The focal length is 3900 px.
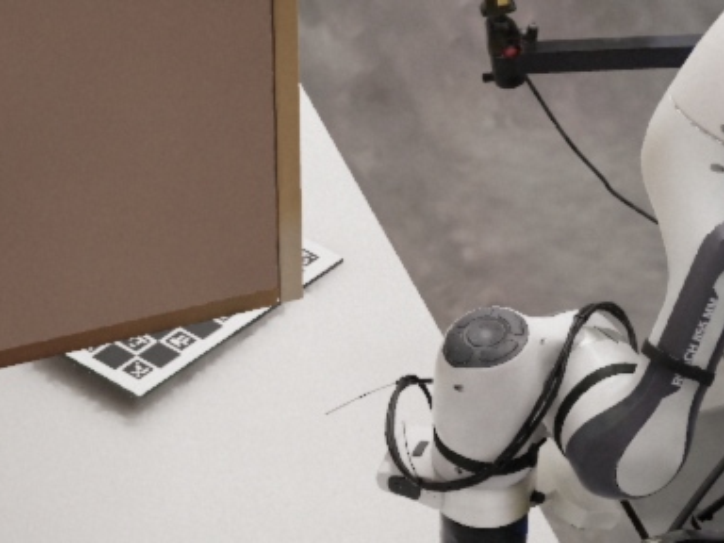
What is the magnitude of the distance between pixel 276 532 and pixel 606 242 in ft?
5.717

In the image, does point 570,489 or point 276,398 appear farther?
point 276,398

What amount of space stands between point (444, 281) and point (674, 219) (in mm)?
2029

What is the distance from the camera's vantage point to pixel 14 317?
2.898 meters

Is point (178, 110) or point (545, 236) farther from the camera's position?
point (545, 236)

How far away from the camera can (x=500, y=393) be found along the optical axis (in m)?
3.137

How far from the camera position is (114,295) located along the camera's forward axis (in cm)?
291.7

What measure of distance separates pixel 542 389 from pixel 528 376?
43mm

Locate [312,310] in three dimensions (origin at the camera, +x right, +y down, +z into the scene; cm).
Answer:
(-4.8, 3.7, 374.0)

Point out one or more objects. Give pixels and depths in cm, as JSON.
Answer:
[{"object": "brown rectangular panel", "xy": [287, 174], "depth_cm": 290.2}]

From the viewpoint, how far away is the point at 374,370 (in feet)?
12.050

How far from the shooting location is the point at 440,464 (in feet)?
10.529

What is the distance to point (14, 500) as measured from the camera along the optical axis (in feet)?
11.606

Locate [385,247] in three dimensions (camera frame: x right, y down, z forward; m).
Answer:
(0.023, -0.023, 3.812)

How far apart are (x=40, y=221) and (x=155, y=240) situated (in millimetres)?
96

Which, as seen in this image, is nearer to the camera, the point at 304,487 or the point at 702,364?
the point at 702,364

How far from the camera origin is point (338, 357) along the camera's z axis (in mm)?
3687

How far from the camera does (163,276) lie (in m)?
2.922
